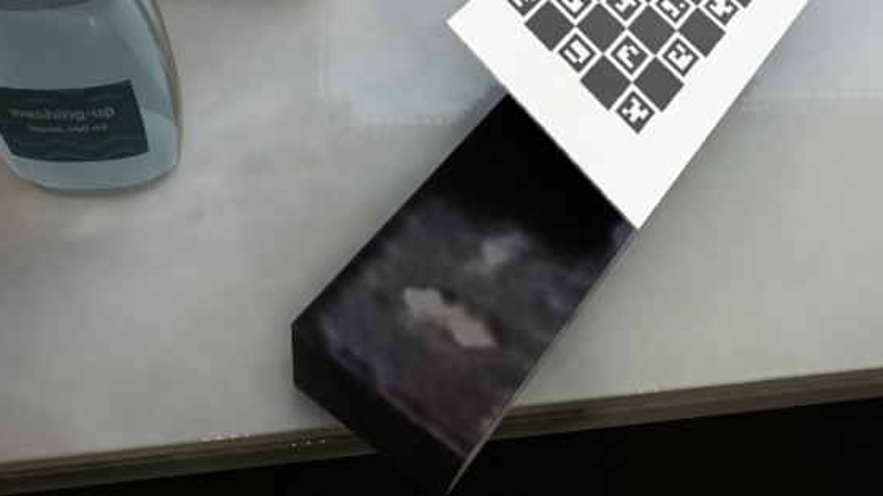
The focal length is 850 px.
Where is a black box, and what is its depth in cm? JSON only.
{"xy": [431, 381], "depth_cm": 31.8}
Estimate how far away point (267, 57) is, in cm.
47.7
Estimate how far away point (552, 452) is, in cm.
48.7
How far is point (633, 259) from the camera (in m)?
0.43
